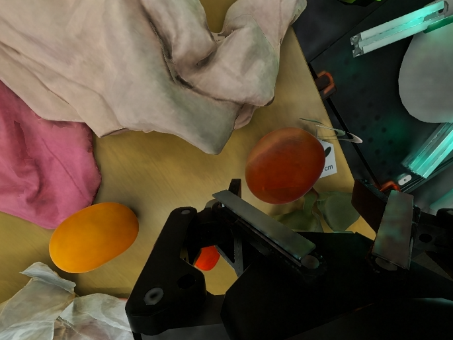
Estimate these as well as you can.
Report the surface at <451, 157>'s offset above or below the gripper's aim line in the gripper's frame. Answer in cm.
3.2 centimetres down
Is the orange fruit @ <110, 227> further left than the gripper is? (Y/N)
Y
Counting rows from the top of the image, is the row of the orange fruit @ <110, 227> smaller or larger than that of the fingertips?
larger
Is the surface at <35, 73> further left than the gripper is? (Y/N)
Y
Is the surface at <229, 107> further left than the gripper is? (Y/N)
Y
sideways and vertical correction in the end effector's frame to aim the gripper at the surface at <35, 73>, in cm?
21.7 centimetres to the left, 8.6 centimetres up
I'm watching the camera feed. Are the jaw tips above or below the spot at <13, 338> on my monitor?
above
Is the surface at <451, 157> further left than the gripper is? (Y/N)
N
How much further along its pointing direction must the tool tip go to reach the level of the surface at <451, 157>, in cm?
about 18.4 centimetres
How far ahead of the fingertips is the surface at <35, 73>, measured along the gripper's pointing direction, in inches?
about 1.1 inches
